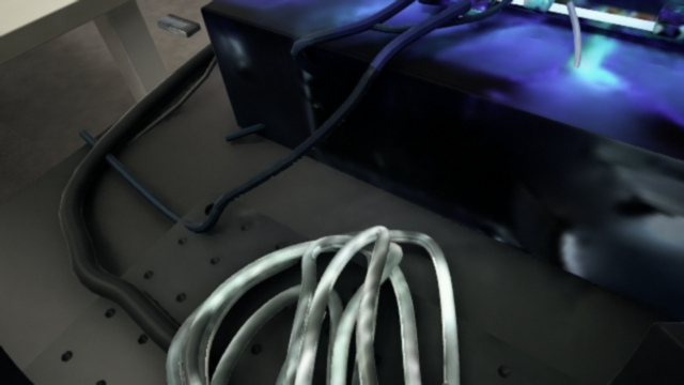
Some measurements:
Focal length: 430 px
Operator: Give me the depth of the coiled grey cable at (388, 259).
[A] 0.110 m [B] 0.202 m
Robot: [B]
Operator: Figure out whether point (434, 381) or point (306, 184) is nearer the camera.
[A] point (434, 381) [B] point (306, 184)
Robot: [A]
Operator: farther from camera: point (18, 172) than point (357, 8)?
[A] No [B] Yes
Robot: [B]
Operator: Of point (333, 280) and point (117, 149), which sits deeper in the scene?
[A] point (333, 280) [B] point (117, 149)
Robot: [B]
